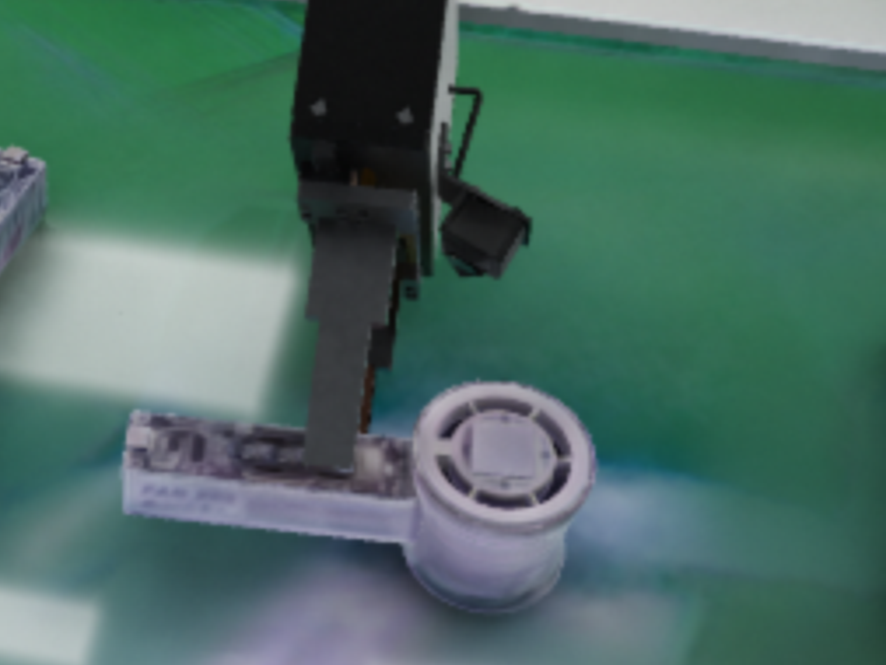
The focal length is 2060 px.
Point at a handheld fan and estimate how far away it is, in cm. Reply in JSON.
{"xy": [471, 449], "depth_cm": 65.7}
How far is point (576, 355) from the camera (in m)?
0.758
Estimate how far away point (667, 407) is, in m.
0.738
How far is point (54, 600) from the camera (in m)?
0.692
